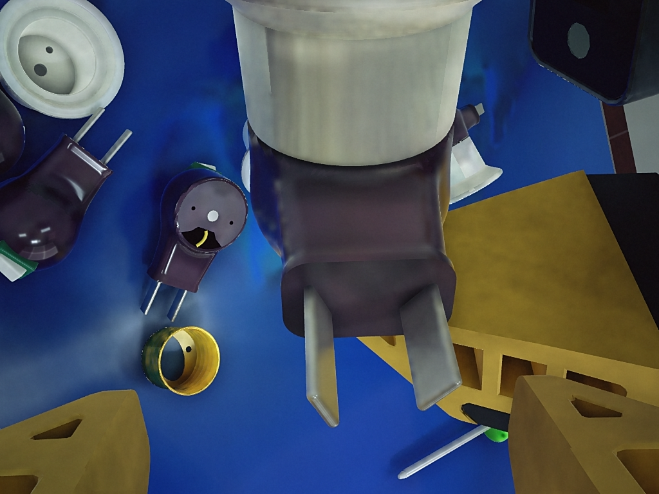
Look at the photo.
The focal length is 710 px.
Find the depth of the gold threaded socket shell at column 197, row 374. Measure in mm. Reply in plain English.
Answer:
In camera coordinates, the gold threaded socket shell at column 197, row 374 has a depth of 318 mm.
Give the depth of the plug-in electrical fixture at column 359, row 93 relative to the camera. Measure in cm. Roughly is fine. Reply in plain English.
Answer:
The depth of the plug-in electrical fixture at column 359, row 93 is 9 cm.
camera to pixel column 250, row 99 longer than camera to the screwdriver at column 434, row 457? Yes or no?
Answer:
no
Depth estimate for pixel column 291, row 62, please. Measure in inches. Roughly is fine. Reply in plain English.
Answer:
From the lens, pixel column 291, row 62 is about 4 in away.
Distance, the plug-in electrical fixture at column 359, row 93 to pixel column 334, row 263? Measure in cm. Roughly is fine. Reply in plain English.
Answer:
The straight-line distance between the plug-in electrical fixture at column 359, row 93 and pixel column 334, row 263 is 2 cm.
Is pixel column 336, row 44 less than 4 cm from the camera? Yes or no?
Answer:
no
